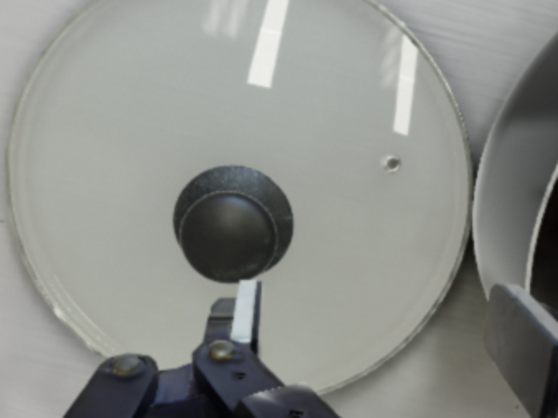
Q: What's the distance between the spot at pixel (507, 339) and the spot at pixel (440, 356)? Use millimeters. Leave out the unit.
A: 199
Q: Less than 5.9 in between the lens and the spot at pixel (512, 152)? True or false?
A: False.
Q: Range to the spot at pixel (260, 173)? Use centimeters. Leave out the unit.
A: 27
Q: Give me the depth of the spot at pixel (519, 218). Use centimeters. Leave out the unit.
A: 21
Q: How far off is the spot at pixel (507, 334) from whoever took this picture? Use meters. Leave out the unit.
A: 0.15
